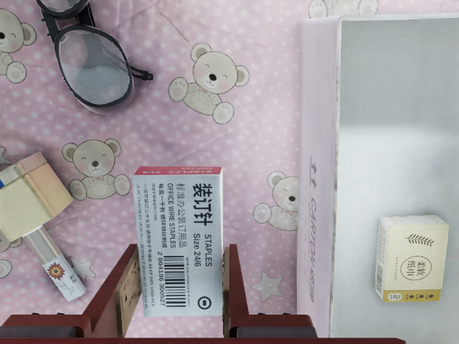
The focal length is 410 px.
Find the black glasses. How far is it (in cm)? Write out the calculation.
Pixel: (82, 62)
Edges: (60, 70), (105, 32)
Span in pixels = √((105 - 60)² + (70 - 32)²) = 59 px
True span ≈ 4.7 cm
Depth = focal length · true span / span in pixels = 410 · 4.7 / 59 = 32.7 cm
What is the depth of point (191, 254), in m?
0.182
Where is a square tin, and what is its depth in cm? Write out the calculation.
Pixel: (39, 186)
Edges: (16, 178), (42, 224)
Span in pixels = √((42 - 16)² + (224 - 178)²) = 53 px
True span ≈ 4.1 cm
Depth = focal length · true span / span in pixels = 410 · 4.1 / 53 = 31.7 cm
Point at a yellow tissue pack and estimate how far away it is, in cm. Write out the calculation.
Pixel: (411, 239)
Edges: (408, 301), (414, 215)
Span in pixels = √((414 - 408)² + (301 - 215)²) = 86 px
True span ≈ 7.8 cm
Depth = focal length · true span / span in pixels = 410 · 7.8 / 86 = 37.2 cm
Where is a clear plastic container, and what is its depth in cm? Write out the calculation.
Pixel: (46, 251)
Edges: (33, 232), (78, 297)
Span in pixels = √((78 - 33)² + (297 - 232)²) = 79 px
True span ≈ 7.4 cm
Depth = focal length · true span / span in pixels = 410 · 7.4 / 79 = 38.4 cm
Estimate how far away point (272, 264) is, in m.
0.393
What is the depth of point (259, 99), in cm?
35.3
